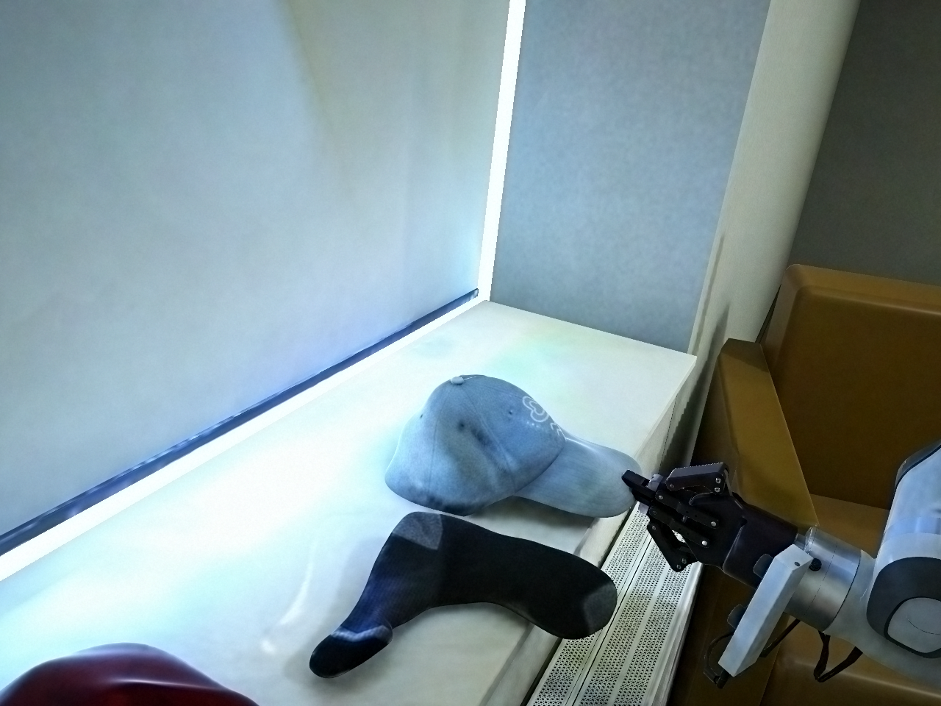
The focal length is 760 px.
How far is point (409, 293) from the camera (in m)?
1.13
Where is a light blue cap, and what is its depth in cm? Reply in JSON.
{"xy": [453, 453], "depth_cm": 78.5}
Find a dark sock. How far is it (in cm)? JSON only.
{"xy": [420, 573], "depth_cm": 67.3}
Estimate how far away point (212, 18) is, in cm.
67.3
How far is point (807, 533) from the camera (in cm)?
75.5
